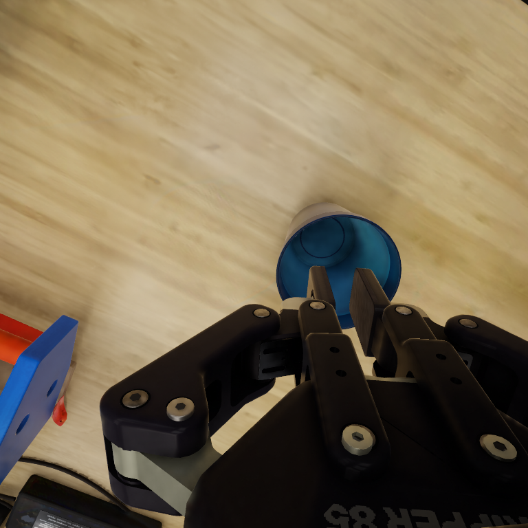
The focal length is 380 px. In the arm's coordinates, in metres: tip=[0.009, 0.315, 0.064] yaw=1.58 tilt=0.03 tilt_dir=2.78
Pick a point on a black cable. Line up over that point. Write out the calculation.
Black cable: pixel (42, 463)
Where the gripper would land: (308, 212)
Error right in the image ~ -0.252 m
Error up in the image ~ -0.285 m
Image right, in the arm's axes = (cos(yaw), sin(yaw)) = (cos(1.58), sin(1.58)) = (-0.009, 1.000)
Image up, in the arm's axes = (-sin(yaw), cos(yaw)) = (-1.000, -0.009)
Move = error right * image right + error up * image up = -0.252 * (-0.009, 1.000) + (-0.285) * (-1.000, -0.009) = (0.287, -0.249) m
Target = tip + move = (0.009, 0.315) + (0.287, -0.249) = (0.296, 0.066) m
Distance to move = sqrt(0.287**2 + (-0.249)**2) = 0.380 m
Already lined up (within 0.02 m)? 0.380 >= 0.02, so no
